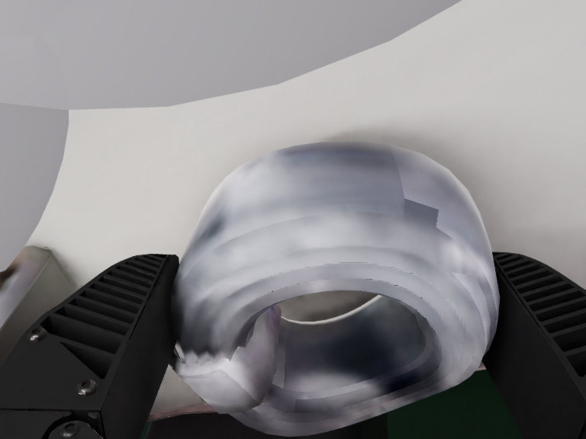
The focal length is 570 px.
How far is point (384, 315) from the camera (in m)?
0.165
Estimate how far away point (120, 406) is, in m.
0.115
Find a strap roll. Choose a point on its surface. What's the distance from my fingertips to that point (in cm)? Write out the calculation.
Where the fingertips would meet: at (321, 252), depth ≈ 17.8 cm
Strap roll: at (285, 225), depth ≈ 13.0 cm
Ahead = object depth - fingertip depth = 13.0 - 17.8 = -4.8 cm
Right of the fingertips ≈ -1.1 cm
Down from the fingertips ≈ -0.9 cm
Total distance = sqrt(ahead^2 + right^2 + down^2) = sqrt((-4.8)^2 + (-1.1)^2 + (-0.9)^2) = 5.0 cm
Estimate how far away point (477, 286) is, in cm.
12.8
